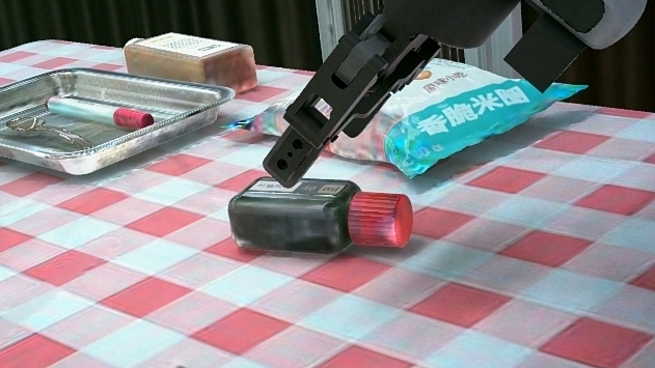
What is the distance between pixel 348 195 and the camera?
2.241ft

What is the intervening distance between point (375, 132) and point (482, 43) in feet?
0.744

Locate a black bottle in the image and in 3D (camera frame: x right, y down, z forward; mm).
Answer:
[273,225], at (-32, 25, 685)

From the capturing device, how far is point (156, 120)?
3.240 ft

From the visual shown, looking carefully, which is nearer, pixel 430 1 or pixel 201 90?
pixel 430 1

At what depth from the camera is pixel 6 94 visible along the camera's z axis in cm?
106.7

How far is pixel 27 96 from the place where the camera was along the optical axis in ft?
3.547

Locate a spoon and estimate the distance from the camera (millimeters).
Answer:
(30, 122), 1016 millimeters

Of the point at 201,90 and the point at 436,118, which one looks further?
the point at 201,90

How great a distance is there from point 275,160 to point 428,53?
3.97 inches

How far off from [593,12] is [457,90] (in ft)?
0.983

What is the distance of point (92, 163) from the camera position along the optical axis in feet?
2.864

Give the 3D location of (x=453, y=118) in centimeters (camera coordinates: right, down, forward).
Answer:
(8.9, -4.6, 81.8)

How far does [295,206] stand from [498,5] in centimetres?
17.8

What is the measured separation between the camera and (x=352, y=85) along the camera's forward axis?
56.6cm

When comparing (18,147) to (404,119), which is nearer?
(404,119)

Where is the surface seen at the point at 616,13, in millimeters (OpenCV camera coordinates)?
(133, -79, 538)

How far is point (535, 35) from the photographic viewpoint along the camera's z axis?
54.3cm

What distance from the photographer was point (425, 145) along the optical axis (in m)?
0.794
